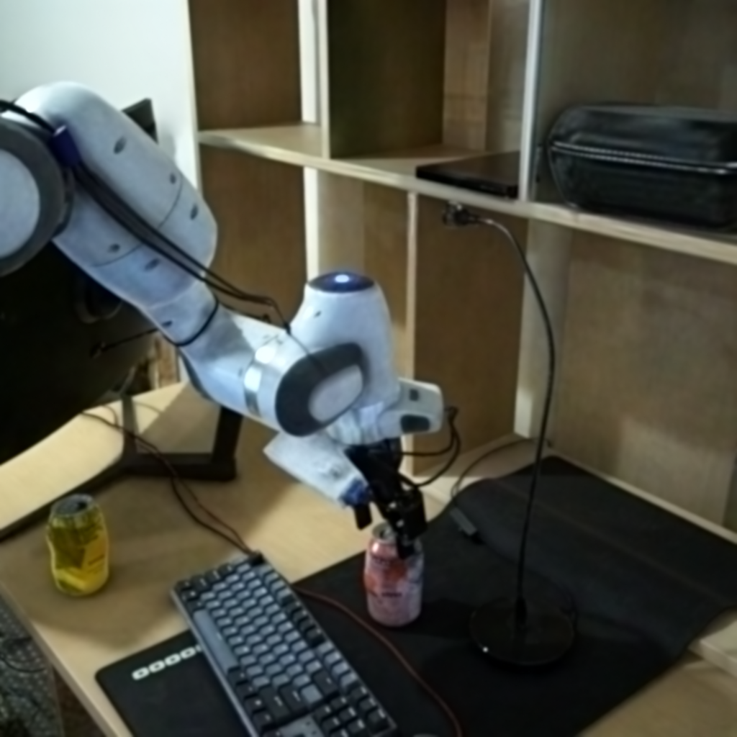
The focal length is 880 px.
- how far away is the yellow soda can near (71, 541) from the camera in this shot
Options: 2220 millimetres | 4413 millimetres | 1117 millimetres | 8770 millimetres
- 1117 millimetres
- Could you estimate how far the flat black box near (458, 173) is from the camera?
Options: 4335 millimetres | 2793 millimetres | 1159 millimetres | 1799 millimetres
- 1159 millimetres
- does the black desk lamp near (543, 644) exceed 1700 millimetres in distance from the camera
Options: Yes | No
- No
